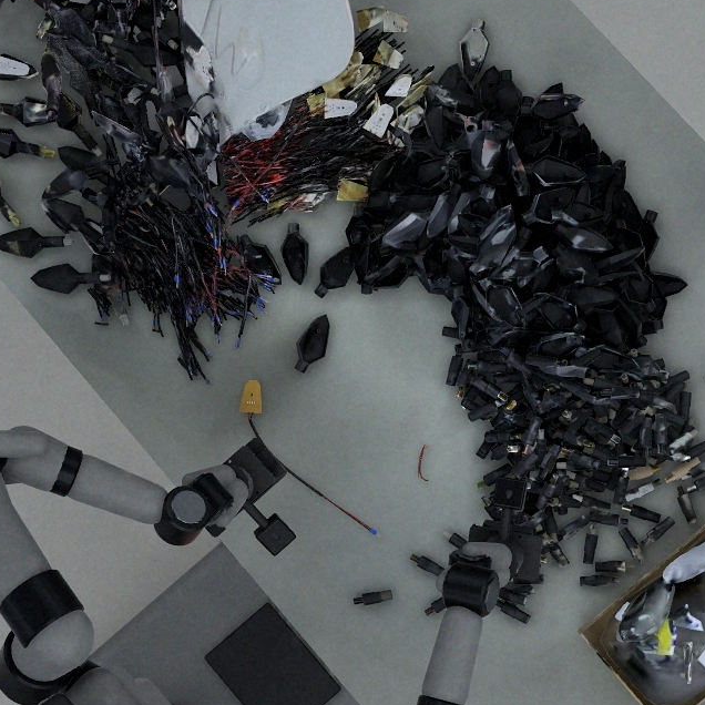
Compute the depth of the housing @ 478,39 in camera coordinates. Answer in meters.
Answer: 3.39 meters
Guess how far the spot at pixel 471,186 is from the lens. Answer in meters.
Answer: 3.27 meters
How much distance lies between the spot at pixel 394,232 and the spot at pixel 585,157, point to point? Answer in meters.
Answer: 0.30 meters
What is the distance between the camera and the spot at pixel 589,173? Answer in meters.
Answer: 3.29 meters
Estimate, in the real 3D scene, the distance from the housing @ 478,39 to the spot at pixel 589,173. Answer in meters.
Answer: 0.28 meters
